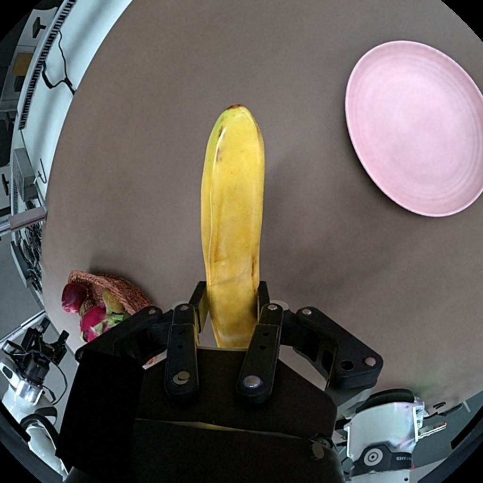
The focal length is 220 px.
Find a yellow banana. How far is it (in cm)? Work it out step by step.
Location: (234, 270)
Opposite edges: (201, 224), (261, 227)
Span in the image = √((261 − 201)² + (227 − 224)²) = 60 px
True span ≈ 3.8 cm
Distance = focal length × true span ÷ span in the image = 220 × 3.8 ÷ 60 = 13.9 cm
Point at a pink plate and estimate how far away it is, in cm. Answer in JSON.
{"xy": [441, 129], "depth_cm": 14.6}
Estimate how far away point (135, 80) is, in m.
0.260
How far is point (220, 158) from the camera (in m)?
0.106
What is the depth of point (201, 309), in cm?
13.3
